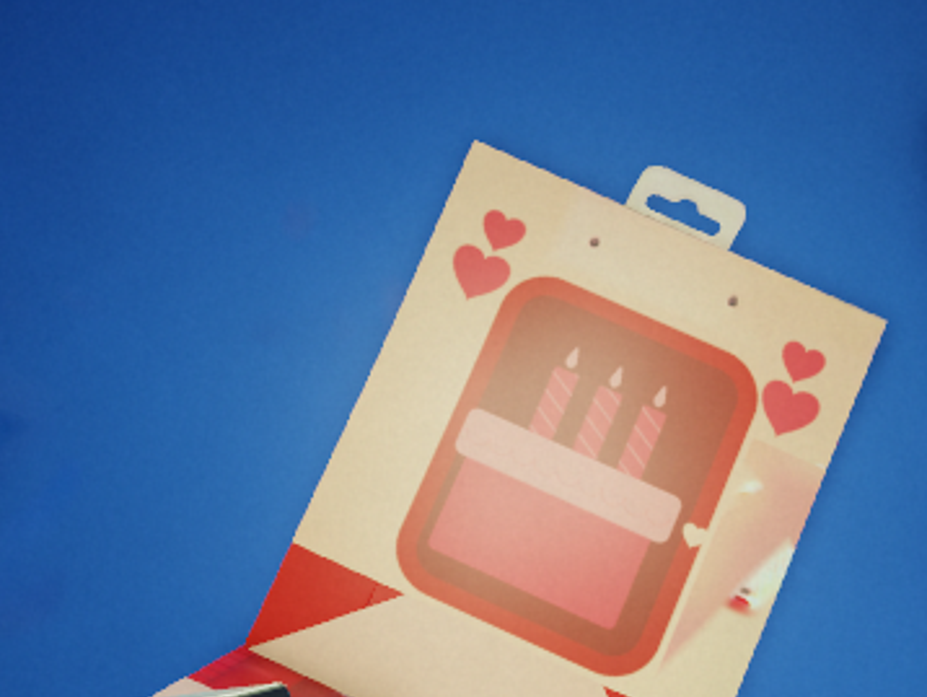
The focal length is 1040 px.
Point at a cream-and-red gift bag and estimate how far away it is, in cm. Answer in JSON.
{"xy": [438, 641], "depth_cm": 42.9}
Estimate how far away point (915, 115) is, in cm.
44.9
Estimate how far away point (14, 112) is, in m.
0.446
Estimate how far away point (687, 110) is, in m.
0.449
